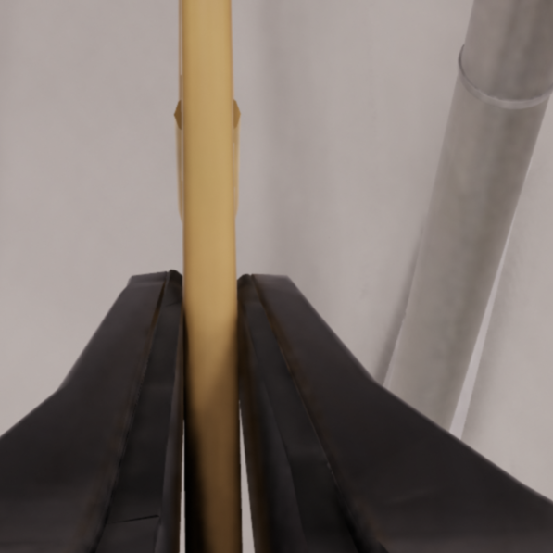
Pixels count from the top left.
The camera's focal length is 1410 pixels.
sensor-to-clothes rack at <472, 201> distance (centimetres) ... 35
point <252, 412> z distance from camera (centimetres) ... 13
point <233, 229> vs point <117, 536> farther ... point <233, 229>
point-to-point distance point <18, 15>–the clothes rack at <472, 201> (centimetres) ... 36
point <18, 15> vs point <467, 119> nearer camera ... point <467, 119>
